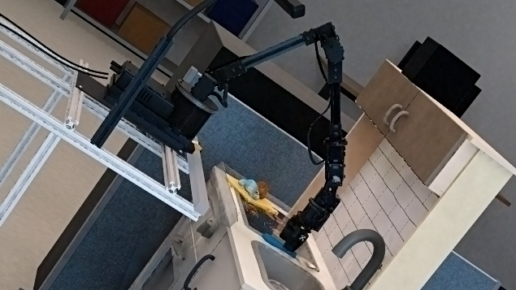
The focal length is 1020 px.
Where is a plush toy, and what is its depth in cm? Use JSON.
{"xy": [252, 187], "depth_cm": 229.3}
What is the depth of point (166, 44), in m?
1.700
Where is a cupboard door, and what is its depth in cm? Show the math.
Location: (375, 96)
Edges: (369, 118), (403, 74)
Span in pixels = √((403 - 369)² + (118 - 74)²) = 56 px
Actual span ≈ 11.6 cm
Distance from the camera = focal length × actual span / span in pixels = 1020 × 11.6 / 56 = 211.3 cm
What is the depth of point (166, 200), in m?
1.795
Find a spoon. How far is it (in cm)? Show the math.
Location: (309, 265)
Edges: (262, 234), (316, 269)
Span in pixels = √((316 - 262)² + (269 - 234)²) = 64 px
Actual span ≈ 14.1 cm
Distance from the camera = focal length × actual span / span in pixels = 1020 × 14.1 / 64 = 224.7 cm
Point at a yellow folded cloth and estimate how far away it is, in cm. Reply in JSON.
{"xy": [232, 181], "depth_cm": 230.4}
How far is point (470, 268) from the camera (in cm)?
276.0
